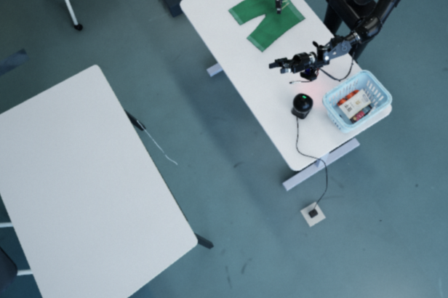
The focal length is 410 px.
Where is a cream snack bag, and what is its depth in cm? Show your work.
Pixel: (353, 104)
Endpoints: (344, 112), (367, 95)
Size in the image = sqrt((367 - 344)^2 + (112 - 95)^2) = 29 px
True size ≈ 14.8 cm
Depth = focal length * true size / size in the image = 410 * 14.8 / 29 = 209.2 cm
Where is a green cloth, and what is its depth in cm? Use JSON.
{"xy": [286, 21], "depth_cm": 225.9}
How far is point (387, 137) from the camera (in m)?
2.787
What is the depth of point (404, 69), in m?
2.951
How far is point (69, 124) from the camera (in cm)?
212.8
